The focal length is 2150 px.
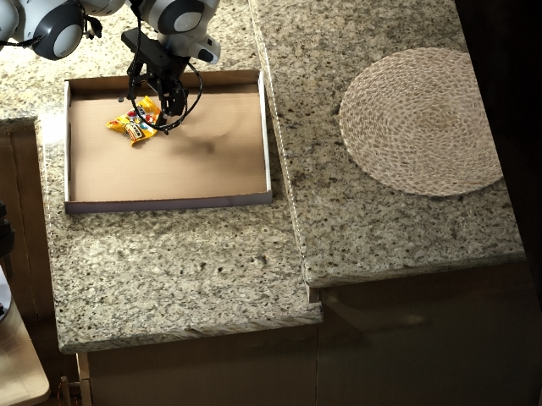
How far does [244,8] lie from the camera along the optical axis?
4586 mm

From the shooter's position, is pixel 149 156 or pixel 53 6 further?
pixel 149 156

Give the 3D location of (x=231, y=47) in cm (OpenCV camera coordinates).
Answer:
(-8.3, -32.6, 451.6)

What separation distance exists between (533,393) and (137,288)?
91.7 centimetres

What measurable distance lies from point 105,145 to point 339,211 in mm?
542

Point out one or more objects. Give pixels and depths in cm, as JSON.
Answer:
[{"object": "brown cabinet", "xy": [87, 398], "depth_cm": 426.0}]

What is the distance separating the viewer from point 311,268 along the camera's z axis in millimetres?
4021

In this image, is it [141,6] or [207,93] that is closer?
[141,6]

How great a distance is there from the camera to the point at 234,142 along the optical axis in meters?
4.356

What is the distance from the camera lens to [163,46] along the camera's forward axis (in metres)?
4.244

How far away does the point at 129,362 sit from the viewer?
13.722ft

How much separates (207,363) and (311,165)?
0.441 metres

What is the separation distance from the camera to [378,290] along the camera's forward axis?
411.9cm

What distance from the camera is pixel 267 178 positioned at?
4257 mm

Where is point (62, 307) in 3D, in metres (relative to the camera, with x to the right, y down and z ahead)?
(-0.399, 0.200, 4.108)

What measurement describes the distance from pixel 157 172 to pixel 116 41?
0.371 meters

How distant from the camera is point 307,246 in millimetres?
4052

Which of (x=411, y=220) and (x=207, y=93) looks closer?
(x=411, y=220)
